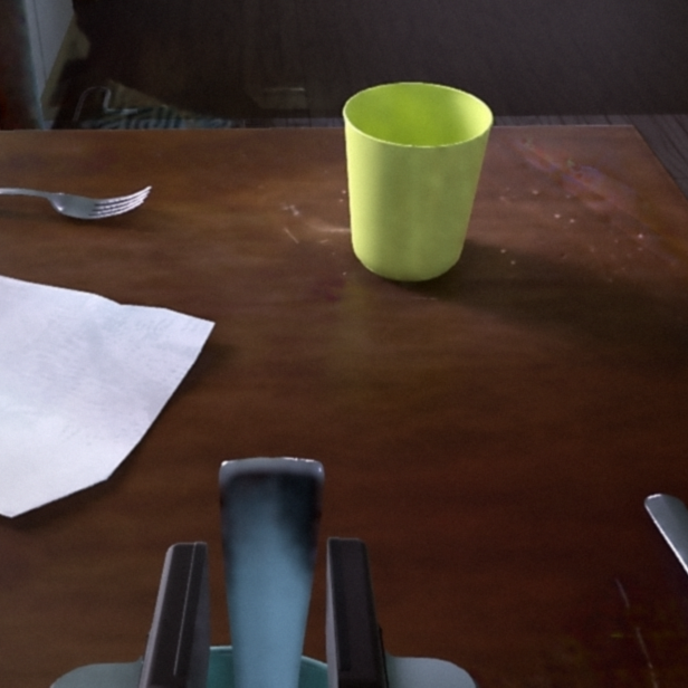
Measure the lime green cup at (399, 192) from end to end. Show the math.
True size ~ 10.6 cm
Endpoints: (380, 275), (425, 83)
Apparent size = sqrt((425 - 380)**2 + (275 - 83)**2) = 197 px
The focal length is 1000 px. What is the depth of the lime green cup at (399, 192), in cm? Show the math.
Distance from the camera = focal length * true size / apparent size = 1000 * 10.6 / 197 = 53.8 cm
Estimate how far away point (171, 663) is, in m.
0.134
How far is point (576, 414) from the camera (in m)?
0.454
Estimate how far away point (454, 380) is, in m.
0.473
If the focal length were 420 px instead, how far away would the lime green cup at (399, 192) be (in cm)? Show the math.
Distance from the camera = focal length * true size / apparent size = 420 * 10.6 / 197 = 22.6 cm
